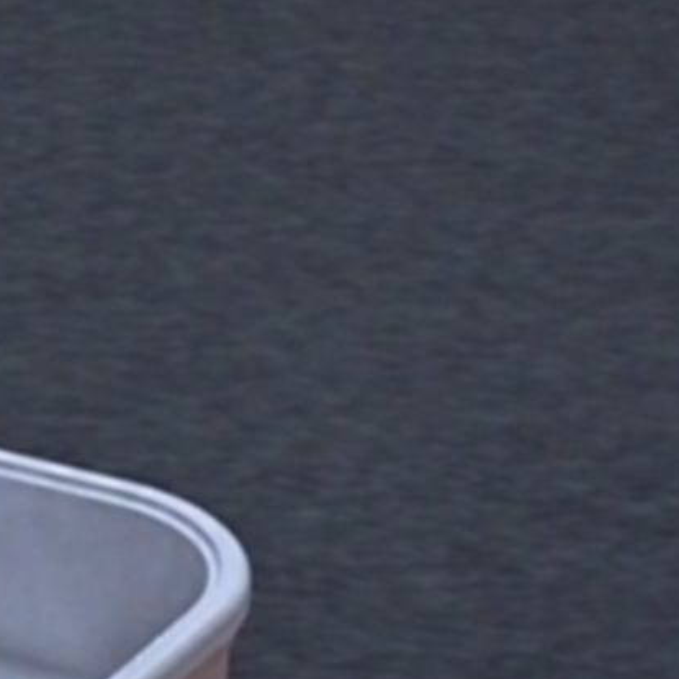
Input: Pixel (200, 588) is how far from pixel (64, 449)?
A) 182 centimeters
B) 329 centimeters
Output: A
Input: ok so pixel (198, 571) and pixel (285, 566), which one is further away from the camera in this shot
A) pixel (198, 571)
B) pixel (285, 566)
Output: B
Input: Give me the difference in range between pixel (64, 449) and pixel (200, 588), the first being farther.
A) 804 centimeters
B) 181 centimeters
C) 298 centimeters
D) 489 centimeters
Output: B
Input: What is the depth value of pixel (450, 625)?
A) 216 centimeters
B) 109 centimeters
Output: A
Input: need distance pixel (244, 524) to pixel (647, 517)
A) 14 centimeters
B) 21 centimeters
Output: B
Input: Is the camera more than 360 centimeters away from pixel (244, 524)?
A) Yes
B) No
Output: B
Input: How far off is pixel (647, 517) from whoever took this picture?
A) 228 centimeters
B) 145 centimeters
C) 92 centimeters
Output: A
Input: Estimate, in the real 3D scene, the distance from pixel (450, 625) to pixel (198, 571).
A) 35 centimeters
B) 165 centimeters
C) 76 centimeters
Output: B
